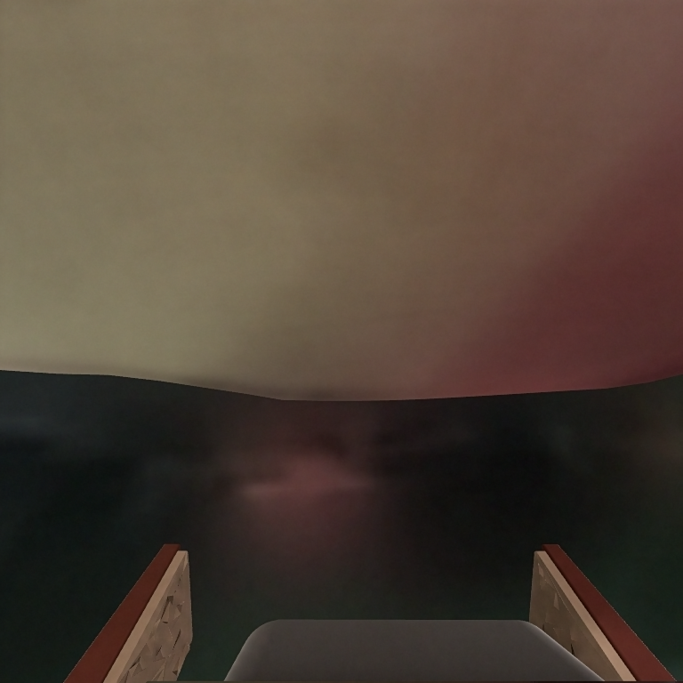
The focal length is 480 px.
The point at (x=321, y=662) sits 29 mm from the camera.
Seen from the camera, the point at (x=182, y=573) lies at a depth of 102 mm.
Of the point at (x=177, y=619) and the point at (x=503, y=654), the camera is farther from the point at (x=177, y=619).
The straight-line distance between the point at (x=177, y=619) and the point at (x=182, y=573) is 9 mm.
